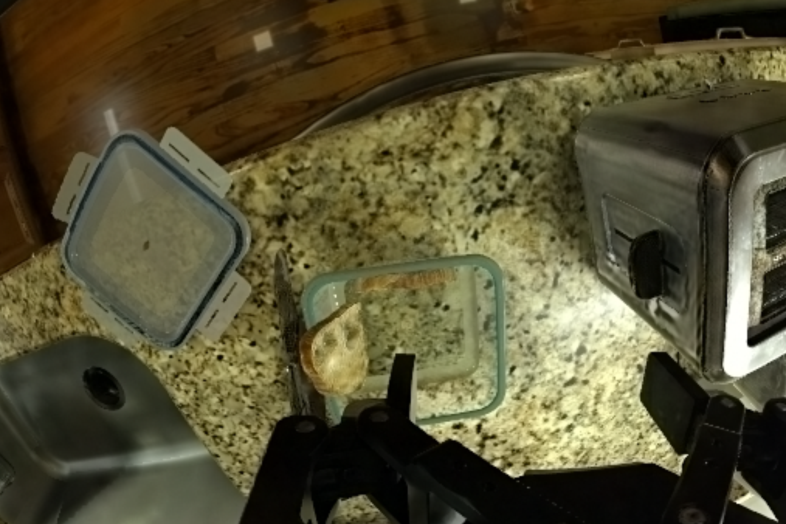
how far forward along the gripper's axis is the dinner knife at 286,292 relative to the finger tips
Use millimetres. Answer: 222 mm.
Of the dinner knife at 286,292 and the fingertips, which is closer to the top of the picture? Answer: The dinner knife at 286,292.
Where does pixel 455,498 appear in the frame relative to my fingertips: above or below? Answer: Below.
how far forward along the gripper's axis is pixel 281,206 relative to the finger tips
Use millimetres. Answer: 216 mm.
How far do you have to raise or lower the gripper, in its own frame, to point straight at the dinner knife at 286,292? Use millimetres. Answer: 45 mm down.
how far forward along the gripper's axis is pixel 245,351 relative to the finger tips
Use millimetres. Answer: 224 mm.
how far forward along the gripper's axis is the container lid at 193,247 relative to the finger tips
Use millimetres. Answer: 203 mm.
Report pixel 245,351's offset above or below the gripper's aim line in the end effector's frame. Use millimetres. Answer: 108 mm down.
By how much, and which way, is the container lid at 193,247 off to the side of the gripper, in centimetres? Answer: 26.3 cm to the left.
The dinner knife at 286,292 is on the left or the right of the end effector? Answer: Left.
